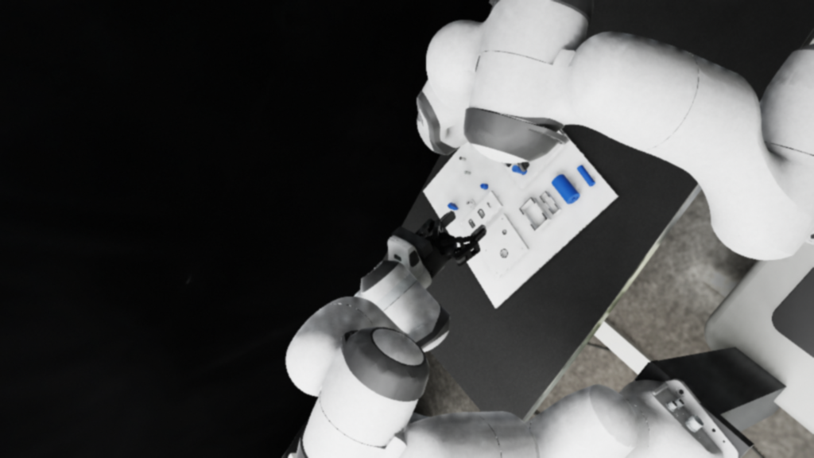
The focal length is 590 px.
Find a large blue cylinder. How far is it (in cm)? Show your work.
Pixel: (568, 189)
Edges: (556, 177), (575, 201)
Size in the image = sqrt((575 - 556)^2 + (201 - 177)^2) = 31 px
Actual size: about 6.5 cm
Depth = focal length * actual size / size in the image = 590 * 6.5 / 31 = 123.7 cm
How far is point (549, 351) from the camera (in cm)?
128.4
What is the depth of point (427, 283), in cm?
118.9
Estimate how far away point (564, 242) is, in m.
1.273
